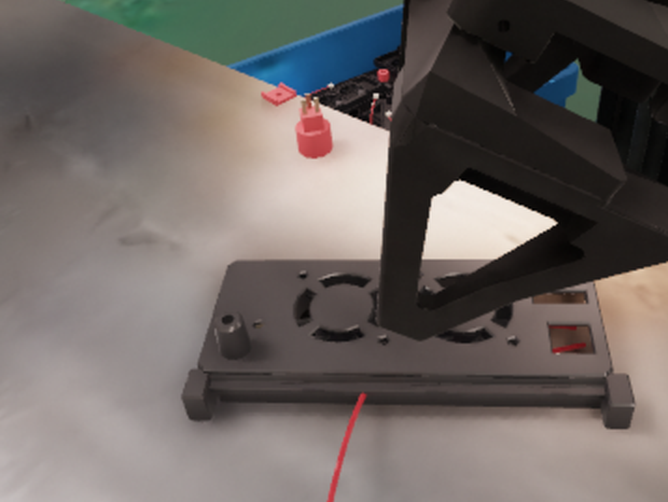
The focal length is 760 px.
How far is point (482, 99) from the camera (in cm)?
13.8
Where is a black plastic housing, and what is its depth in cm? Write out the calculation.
Position in the image: (374, 359)
Endpoints: (205, 338), (607, 346)
Apparent size = √((607 - 205)² + (346 - 338)²) = 402 px
True size ≈ 13.2 cm
Depth = focal length · true size / apparent size = 760 · 13.2 / 402 = 25.0 cm
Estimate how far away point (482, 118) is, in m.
0.140
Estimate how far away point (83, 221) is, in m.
0.345
